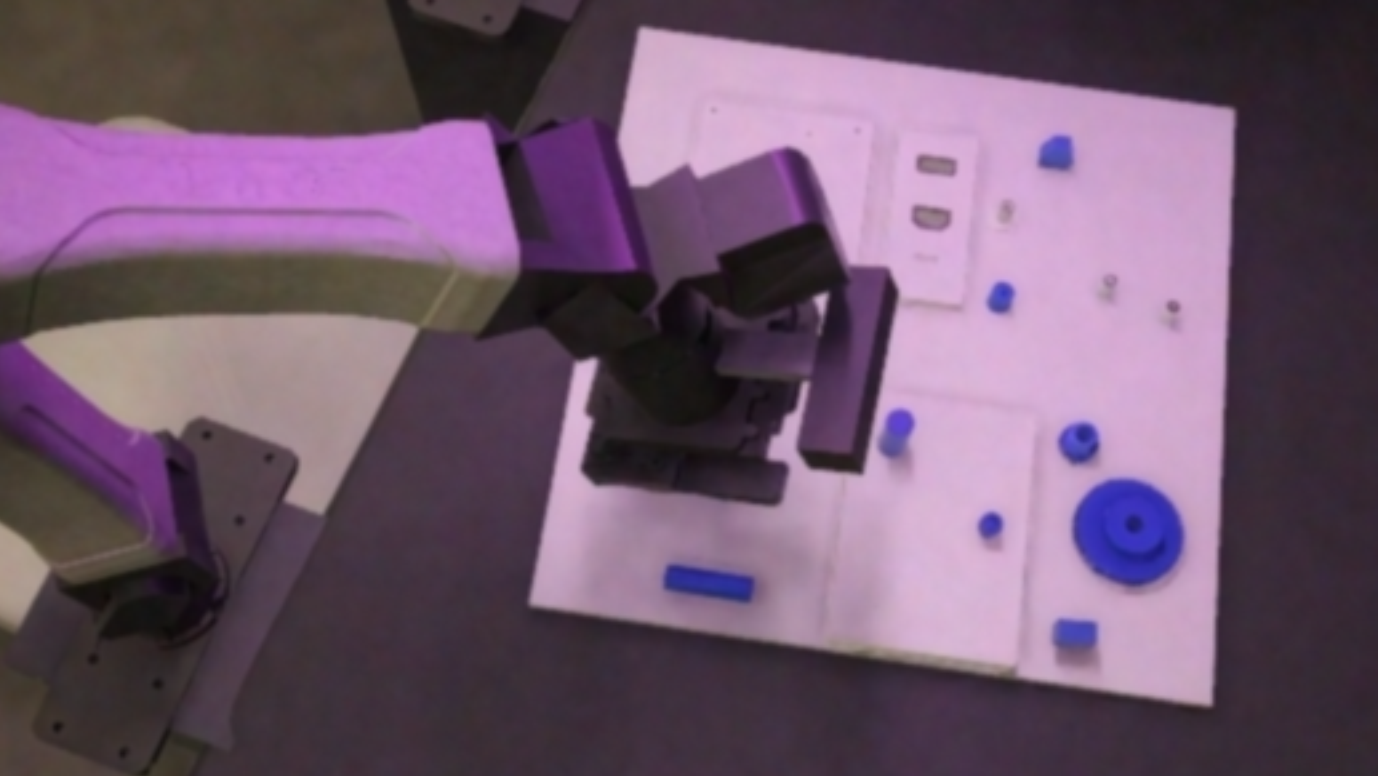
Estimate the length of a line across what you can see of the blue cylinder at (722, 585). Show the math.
Real size ≈ 5.1 cm
Edge pixels: (664, 576), (754, 590)
Apparent size = √((754 - 664)² + (590 - 576)²) = 91 px
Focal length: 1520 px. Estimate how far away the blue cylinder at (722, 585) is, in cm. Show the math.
Depth = focal length × real size / apparent size = 1520 × 5.1 / 91 = 85.2 cm
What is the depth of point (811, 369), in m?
0.670
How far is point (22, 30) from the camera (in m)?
1.840
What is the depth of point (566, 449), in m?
0.883
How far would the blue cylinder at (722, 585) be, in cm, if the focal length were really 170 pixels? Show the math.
Depth = focal length × real size / apparent size = 170 × 5.1 / 91 = 9.5 cm
